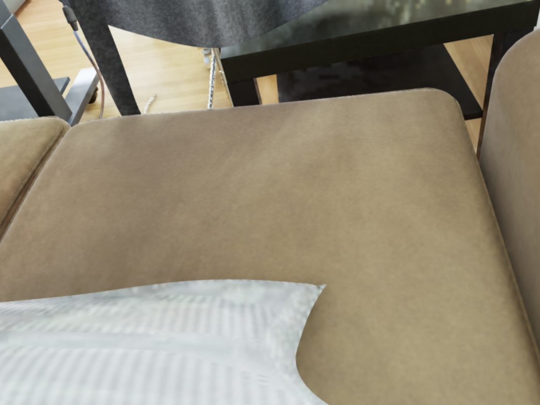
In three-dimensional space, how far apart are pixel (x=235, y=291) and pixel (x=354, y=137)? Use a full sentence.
The straight-line distance between pixel (x=235, y=291) and pixel (x=354, y=137) is 33.2 cm.
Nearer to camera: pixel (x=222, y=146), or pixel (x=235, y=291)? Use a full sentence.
Of pixel (x=235, y=291) and pixel (x=222, y=146), the one nearer the lens is pixel (x=235, y=291).
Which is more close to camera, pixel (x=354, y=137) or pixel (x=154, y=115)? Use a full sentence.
Measured from the camera, the closer of pixel (x=354, y=137) and pixel (x=154, y=115) is pixel (x=354, y=137).
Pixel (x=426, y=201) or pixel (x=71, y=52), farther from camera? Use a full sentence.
Of the two, pixel (x=426, y=201) and pixel (x=71, y=52), the farther is pixel (x=71, y=52).
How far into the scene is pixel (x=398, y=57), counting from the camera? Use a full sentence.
The z-distance from the camera to pixel (x=398, y=57) is 118.0 cm.
